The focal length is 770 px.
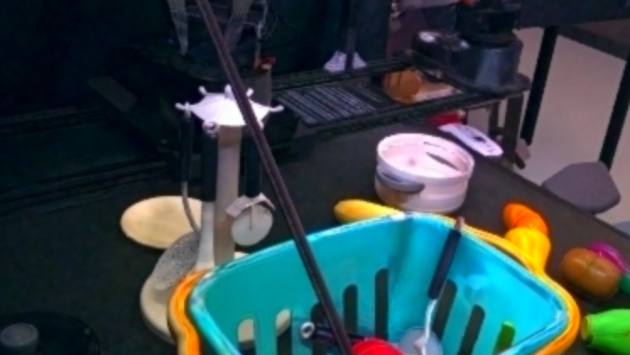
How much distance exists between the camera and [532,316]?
0.564m

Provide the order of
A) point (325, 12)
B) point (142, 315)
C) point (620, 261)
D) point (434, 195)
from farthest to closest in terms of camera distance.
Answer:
point (325, 12) > point (434, 195) > point (620, 261) > point (142, 315)

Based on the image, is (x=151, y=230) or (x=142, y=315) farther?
(x=151, y=230)

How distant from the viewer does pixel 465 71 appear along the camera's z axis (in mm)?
1254

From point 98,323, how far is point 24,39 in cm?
45.6

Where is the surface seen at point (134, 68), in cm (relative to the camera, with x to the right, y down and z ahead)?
(-23.7, -14.5, 104.9)

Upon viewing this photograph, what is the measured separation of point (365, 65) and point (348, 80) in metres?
0.044

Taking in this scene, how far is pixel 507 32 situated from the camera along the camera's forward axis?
4.136 feet

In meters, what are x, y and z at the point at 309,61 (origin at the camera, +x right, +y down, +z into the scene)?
(-0.008, -0.191, 1.272)

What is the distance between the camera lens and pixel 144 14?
1110 millimetres

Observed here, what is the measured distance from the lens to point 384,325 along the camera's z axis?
711 millimetres

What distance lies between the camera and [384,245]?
629 millimetres

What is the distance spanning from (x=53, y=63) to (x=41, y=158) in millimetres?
166

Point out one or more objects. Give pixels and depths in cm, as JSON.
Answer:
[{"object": "white pot", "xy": [411, 169], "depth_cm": 98.2}]

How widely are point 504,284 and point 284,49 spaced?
0.744 m

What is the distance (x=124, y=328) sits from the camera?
2.232 ft

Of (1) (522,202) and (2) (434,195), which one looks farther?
(1) (522,202)

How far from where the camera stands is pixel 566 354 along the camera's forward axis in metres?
0.695
